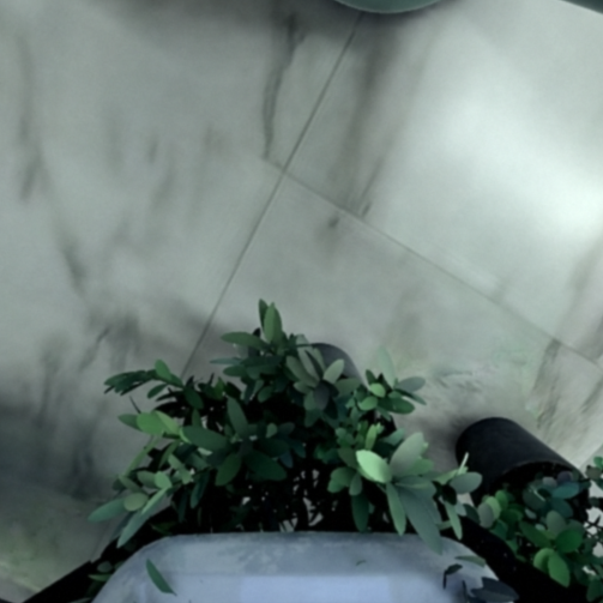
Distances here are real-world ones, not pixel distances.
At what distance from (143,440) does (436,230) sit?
26.4 cm

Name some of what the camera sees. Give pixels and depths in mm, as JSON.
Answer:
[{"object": "green leafy plant", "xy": [540, 513], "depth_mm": 137}, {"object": "green bushy plant", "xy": [317, 389], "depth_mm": 85}]

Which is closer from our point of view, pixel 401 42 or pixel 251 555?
pixel 251 555

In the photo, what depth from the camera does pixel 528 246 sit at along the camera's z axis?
0.18 m

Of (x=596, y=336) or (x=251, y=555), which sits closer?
(x=251, y=555)

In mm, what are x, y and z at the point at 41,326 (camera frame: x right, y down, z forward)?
(-178, 19, 222)

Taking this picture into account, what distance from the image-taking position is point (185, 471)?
0.294ft

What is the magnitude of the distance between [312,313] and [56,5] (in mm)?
215

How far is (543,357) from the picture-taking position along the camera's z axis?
199 mm

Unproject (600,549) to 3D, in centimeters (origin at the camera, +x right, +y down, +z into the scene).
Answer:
(26.3, 21.9, 23.6)

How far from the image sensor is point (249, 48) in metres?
0.17

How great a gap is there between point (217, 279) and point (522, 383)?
0.748ft

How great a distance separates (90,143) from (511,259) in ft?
0.88

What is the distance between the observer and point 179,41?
174 millimetres

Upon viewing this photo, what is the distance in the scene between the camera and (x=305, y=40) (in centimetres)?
16.9

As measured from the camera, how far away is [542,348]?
19.8 centimetres

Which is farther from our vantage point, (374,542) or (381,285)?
(381,285)

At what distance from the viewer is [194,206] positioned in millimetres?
194
